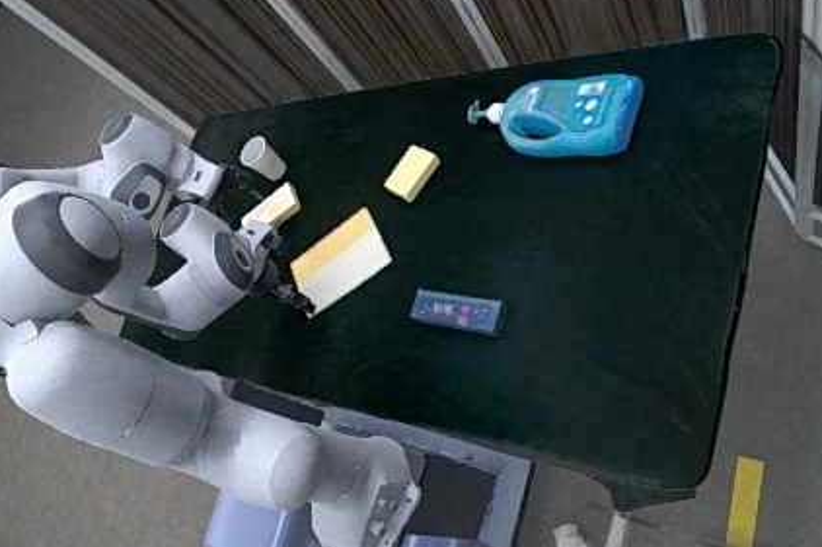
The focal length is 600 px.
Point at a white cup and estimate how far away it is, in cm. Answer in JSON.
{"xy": [250, 156], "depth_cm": 143.2}
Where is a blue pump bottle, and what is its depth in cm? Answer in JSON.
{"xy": [573, 123], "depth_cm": 97.6}
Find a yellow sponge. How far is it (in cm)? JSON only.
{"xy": [406, 178], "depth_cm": 119.0}
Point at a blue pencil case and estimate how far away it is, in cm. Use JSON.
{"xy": [480, 316], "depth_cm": 100.0}
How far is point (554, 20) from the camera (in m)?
1.615
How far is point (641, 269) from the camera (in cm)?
90.6
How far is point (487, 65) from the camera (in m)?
1.843
